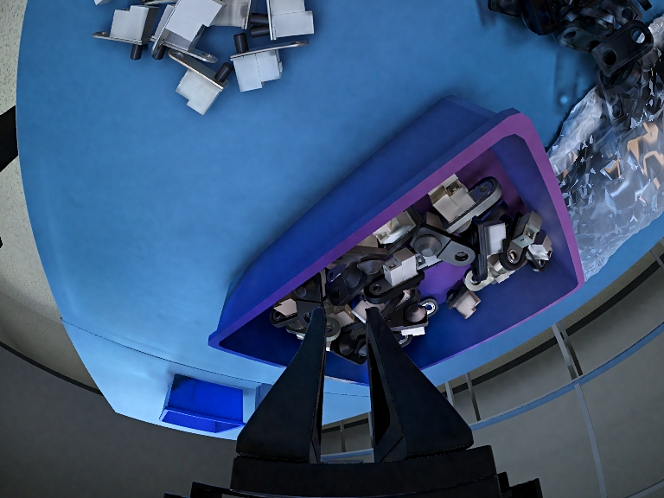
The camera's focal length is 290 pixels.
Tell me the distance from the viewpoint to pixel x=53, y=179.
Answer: Along the camera's viewing axis, pixel x=53, y=179 is 152 mm out.
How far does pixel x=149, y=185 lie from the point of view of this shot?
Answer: From the viewpoint of this photo, pixel x=149, y=185 is 172 mm away.
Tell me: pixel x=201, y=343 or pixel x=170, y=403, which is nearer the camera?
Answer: Looking at pixel x=201, y=343 and pixel x=170, y=403, the camera sits closer to pixel x=201, y=343.
